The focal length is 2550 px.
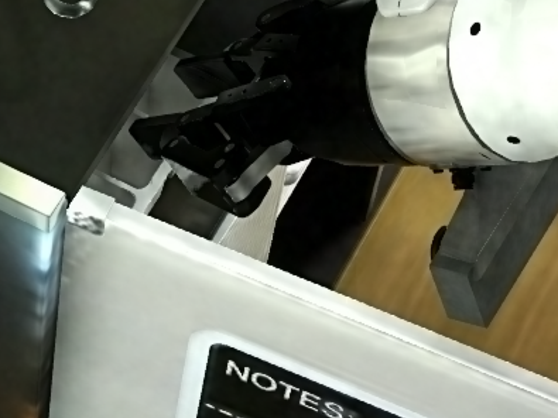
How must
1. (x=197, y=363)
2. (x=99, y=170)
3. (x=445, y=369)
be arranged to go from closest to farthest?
(x=445, y=369)
(x=197, y=363)
(x=99, y=170)

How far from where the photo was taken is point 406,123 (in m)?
1.058

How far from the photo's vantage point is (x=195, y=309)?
40.26 inches

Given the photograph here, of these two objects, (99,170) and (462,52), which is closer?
(462,52)

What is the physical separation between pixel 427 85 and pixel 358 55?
51mm

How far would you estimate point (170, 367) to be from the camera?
3.504 ft

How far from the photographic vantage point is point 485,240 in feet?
3.614

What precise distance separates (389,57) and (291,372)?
13.7 cm

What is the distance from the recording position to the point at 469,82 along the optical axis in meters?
1.027

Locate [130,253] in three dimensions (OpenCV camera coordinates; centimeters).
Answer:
(-5.9, 1.8, 100.8)

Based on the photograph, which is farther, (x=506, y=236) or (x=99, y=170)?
(x=99, y=170)

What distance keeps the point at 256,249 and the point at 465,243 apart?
36.1 centimetres

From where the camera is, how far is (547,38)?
0.993 metres

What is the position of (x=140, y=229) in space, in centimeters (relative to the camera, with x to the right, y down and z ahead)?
(-5.4, 0.8, 99.4)

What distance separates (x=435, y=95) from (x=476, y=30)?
32 mm

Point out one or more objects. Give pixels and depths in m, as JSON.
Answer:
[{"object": "white door", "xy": [283, 413], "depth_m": 1.061}]

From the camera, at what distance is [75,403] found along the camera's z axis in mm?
1126

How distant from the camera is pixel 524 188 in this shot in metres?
1.118
